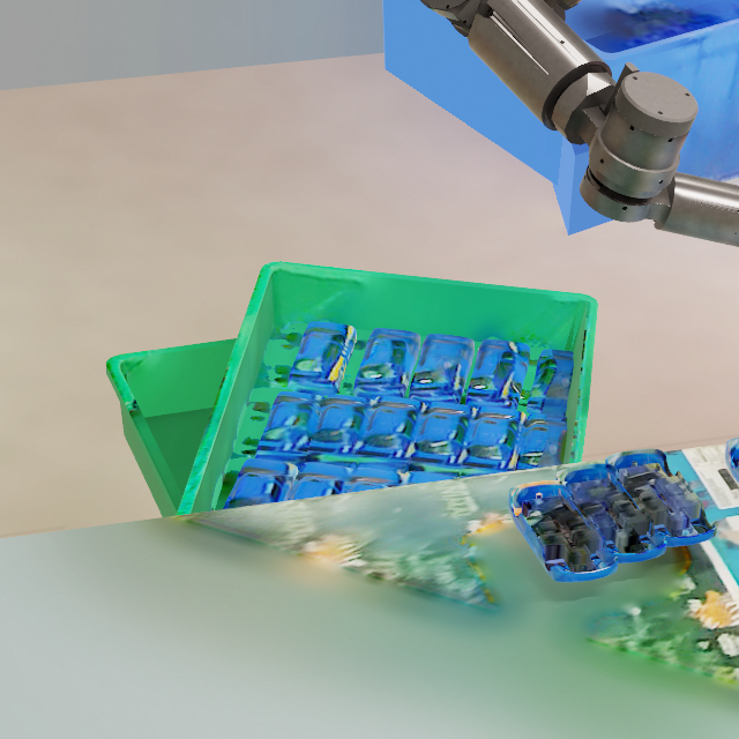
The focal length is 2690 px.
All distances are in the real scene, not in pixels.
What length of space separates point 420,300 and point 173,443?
1.012 ft

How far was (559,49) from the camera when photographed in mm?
2223

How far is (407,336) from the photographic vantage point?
2.90 m

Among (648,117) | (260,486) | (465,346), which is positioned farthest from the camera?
(465,346)

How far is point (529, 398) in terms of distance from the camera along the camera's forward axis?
111.01 inches

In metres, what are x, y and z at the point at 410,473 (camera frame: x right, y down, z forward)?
(0.041, 0.104, 2.683)

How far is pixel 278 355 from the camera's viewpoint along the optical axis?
9.477 ft

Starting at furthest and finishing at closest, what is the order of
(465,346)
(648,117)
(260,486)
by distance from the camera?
(465,346)
(260,486)
(648,117)

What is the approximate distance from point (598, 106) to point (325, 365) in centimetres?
70.7

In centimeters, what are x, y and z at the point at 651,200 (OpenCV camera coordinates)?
(23.2, -13.9, 220.9)

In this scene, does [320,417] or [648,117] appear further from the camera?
[320,417]

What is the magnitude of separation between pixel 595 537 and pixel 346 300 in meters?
0.79

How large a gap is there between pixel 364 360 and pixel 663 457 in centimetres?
61.2

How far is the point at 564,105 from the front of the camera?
7.248 feet

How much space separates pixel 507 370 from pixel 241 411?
289 mm

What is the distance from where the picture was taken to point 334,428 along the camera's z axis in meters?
2.73

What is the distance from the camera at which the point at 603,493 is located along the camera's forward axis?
2262 millimetres

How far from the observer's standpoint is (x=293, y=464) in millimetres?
2701

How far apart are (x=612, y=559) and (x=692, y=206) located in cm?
29.7

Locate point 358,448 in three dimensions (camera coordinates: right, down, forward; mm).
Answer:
(-11, 80, 2720)

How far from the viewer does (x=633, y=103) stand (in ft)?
7.03

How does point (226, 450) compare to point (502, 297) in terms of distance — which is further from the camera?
point (502, 297)

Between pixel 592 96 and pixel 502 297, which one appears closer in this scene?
pixel 592 96
